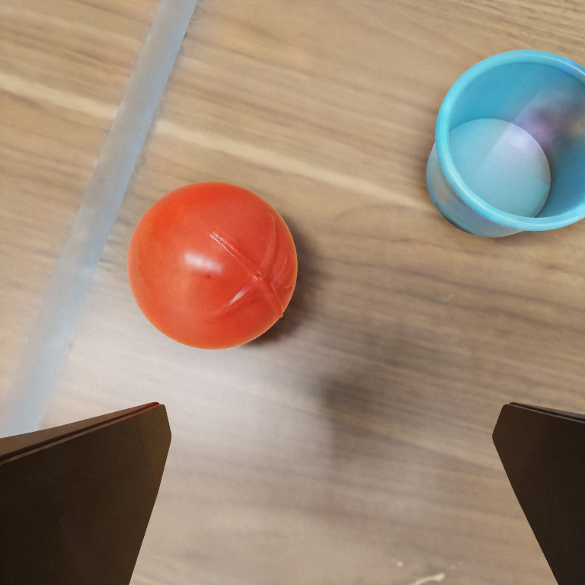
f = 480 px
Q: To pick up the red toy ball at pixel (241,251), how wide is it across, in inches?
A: ~2.4 in.
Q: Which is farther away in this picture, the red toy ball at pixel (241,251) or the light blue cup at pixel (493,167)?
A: The light blue cup.
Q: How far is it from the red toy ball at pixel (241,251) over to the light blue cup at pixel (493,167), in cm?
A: ~14.0 cm.
